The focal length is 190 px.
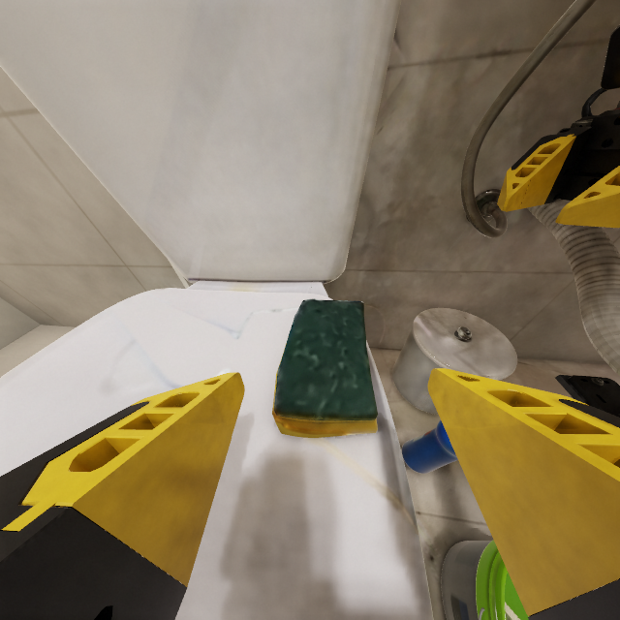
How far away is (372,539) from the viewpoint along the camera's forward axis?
95mm

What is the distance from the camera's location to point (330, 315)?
17.0 cm

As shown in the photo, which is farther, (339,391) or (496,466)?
(339,391)

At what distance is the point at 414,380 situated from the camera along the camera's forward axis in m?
0.485

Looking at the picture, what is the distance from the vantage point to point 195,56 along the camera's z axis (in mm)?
149

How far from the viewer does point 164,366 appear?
179 millimetres

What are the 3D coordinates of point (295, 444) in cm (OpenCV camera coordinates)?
(-1.0, 9.2, 12.7)

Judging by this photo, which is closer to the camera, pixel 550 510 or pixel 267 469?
pixel 550 510

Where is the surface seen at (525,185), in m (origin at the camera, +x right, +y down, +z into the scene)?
(0.202, -0.116, 0.173)

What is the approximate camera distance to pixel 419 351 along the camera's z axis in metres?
0.436

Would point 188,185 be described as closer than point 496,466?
No

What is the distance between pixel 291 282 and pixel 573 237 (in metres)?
0.405

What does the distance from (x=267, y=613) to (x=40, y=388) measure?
25.1cm

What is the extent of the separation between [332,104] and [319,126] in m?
0.018

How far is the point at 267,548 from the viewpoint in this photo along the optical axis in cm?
9.5

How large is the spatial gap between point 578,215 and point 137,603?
309 millimetres

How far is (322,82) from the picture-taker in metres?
0.154
